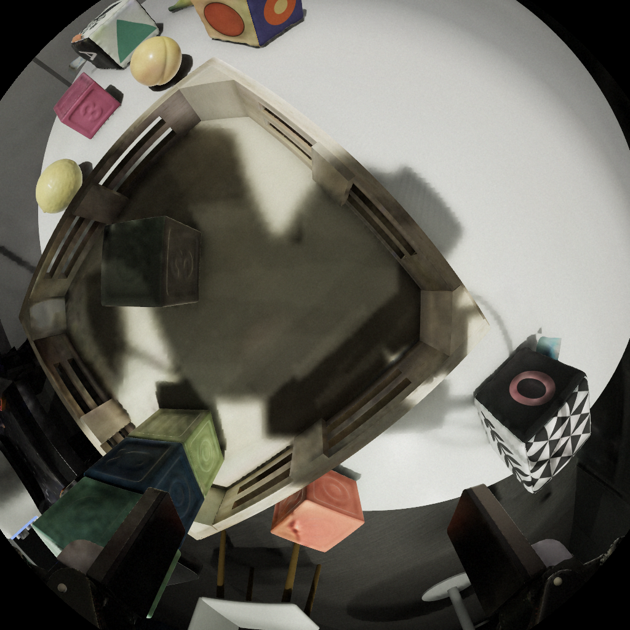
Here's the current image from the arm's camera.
how far away is the pink cube @ column 89, row 122 from the camera in this shot
Answer: 149 millimeters
Estimate the distance from the camera to the green toy block @ column 202, row 434.
Answer: 172 millimeters
I'd like to know which is nearer the camera: the grey block @ column 160, row 254 or pixel column 216, row 548.
Answer: The grey block @ column 160, row 254
For this image, determine the depth of the toy peach @ column 167, row 63.
Answer: 132 millimeters
Depth-wise, the wooden box tray @ column 359, row 298 or pixel column 324, row 176: which comes first?
Answer: Pixel column 324, row 176
